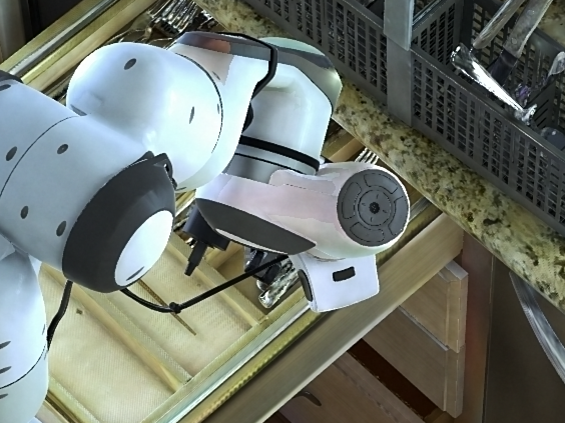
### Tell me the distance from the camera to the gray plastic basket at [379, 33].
Somewhere near 10.6 feet.

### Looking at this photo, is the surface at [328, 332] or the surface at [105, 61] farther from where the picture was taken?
The surface at [328, 332].

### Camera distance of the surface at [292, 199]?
The camera is 9.5 feet from the surface at [292, 199].

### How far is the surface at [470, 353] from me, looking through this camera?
Roughly 11.9 feet.

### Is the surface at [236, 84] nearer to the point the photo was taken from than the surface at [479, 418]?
Yes.

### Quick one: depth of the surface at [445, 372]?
Roughly 11.9 feet from the viewpoint.

